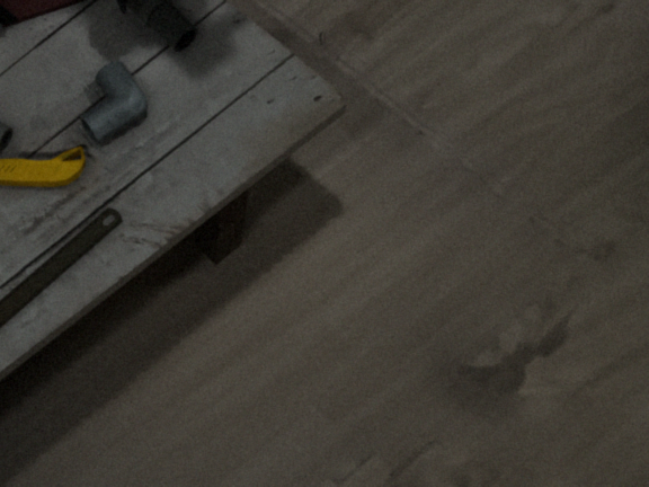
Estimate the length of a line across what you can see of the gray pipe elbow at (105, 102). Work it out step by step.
Real span ≈ 5.9 cm
Edge pixels: (80, 120), (136, 82)
Span in the image = sqrt((136 - 80)^2 + (120 - 82)^2) = 68 px
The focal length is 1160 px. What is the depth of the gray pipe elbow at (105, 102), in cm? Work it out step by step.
Distance from the camera = focal length * real span / span in the image = 1160 * 5.9 / 68 = 100.6 cm
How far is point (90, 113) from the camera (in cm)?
99.8
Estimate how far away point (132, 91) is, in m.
1.004
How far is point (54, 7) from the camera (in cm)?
106.4
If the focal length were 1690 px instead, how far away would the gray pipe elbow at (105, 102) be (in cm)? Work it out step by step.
Distance from the camera = focal length * real span / span in the image = 1690 * 5.9 / 68 = 146.6 cm
